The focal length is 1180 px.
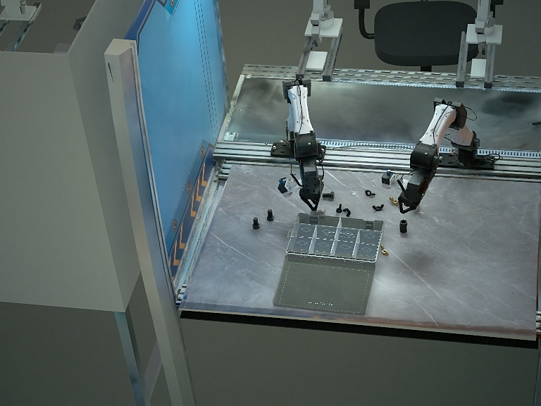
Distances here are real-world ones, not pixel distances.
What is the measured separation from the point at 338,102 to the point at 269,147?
0.36 meters

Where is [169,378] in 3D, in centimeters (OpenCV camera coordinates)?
(-34.6, 60.2, 404.2)

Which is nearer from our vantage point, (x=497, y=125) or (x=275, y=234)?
(x=275, y=234)

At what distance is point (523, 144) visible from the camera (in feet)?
14.06

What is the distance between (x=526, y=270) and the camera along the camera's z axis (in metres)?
3.79

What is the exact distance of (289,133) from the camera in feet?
13.80

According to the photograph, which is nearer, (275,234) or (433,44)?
(275,234)

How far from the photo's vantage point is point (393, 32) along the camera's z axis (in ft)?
17.71

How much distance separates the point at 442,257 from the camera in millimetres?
3867

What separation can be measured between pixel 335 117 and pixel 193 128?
66.3cm

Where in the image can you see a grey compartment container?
(350, 252)

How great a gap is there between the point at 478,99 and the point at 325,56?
665 mm

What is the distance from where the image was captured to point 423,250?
3.90 m

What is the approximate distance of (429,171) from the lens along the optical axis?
146.71 inches

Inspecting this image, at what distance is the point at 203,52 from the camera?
4.13m

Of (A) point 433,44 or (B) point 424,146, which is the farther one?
(A) point 433,44

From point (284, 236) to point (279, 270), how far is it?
16.3 cm

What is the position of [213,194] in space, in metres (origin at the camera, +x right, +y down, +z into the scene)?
(-0.208, -0.032, 4.277)
